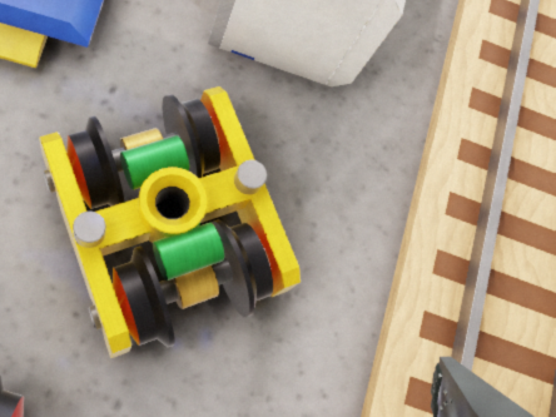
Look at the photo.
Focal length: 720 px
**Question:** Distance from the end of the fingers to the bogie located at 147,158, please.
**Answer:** 11.1 cm.

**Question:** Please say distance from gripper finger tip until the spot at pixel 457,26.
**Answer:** 21.6 cm.

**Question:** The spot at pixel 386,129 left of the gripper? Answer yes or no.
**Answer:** No.

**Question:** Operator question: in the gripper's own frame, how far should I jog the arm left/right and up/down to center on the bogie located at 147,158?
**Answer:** 1.7 cm left; 1.3 cm down.

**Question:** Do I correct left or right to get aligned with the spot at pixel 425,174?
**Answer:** Right.

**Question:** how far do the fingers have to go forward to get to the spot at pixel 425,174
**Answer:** 14.5 cm.

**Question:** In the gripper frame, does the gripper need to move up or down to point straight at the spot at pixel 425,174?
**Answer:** Down.

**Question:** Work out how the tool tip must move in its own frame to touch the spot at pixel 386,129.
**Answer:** 6.5 cm right; 2.6 cm down; 16.4 cm forward.

